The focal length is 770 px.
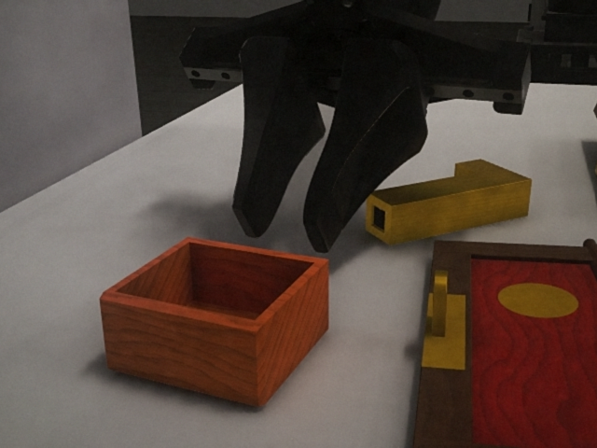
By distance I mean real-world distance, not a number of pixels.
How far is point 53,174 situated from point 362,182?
8.36 inches

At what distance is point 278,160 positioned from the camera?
0.297 metres

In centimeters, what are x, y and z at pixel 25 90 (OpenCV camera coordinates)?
(-14.3, -7.0, 40.1)

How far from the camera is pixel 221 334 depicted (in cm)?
21.2

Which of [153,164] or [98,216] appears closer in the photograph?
[98,216]

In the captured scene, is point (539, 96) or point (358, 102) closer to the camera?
point (358, 102)

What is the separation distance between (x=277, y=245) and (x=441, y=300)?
11.0 cm

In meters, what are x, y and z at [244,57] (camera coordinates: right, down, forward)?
(-0.021, -0.065, 0.300)

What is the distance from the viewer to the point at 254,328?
0.683 ft

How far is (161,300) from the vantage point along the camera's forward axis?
0.254m

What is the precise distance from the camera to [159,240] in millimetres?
336

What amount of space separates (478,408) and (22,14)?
311 mm

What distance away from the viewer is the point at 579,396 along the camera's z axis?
0.209m

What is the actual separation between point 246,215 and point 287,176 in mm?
37

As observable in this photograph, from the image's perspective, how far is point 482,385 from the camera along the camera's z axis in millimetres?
215

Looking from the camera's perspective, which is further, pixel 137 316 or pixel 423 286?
pixel 423 286

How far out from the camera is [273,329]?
216 millimetres
